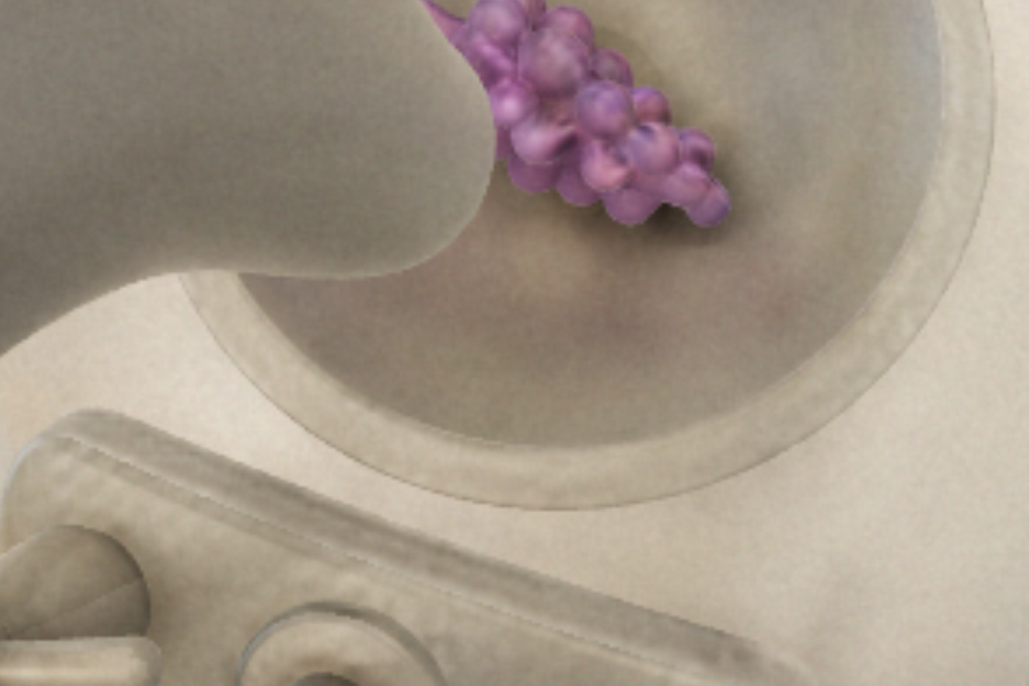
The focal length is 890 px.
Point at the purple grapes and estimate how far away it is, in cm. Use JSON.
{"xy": [544, 82], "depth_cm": 17.2}
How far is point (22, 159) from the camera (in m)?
0.015
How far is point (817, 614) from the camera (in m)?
0.154
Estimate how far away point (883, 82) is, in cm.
17.0
